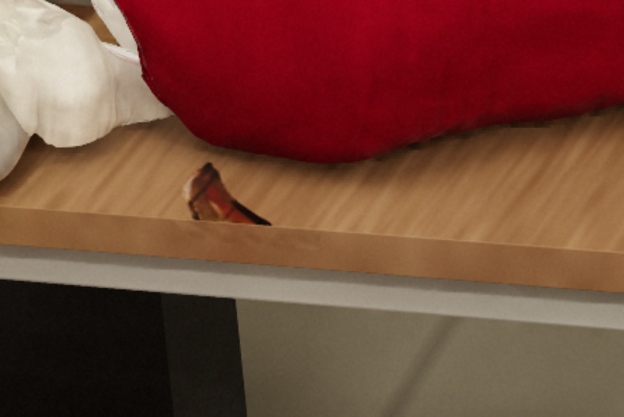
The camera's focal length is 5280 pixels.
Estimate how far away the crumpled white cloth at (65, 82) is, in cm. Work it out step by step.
Real size ≈ 6.4 cm
Endpoints: (36, 133), (94, 32)
Size in the image = √((94 − 36)² + (133 − 32)²) = 116 px
Depth = focal length × real size / size in the image = 5280 × 6.4 / 116 = 291.3 cm
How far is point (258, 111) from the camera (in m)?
2.874
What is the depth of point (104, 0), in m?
3.001
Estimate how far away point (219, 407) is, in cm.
381.3
